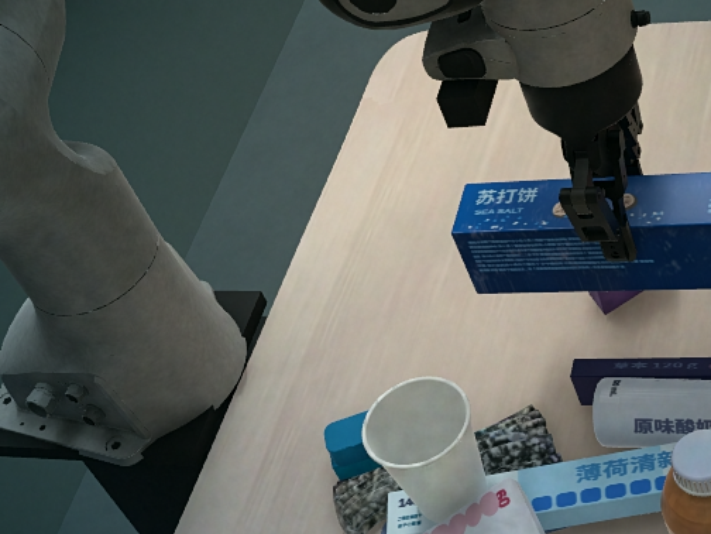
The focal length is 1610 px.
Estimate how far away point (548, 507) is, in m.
1.11
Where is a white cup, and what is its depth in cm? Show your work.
Location: (447, 458)
Endpoints: (393, 479), (471, 409)
Size in pixels = √((471 - 393)² + (479 - 409)²) = 105 px
Real size ≈ 7.2 cm
Depth = focal length × real size / size in pixels = 1610 × 7.2 / 105 = 110.4 cm
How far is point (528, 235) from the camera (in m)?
1.11
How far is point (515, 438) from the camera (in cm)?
118.1
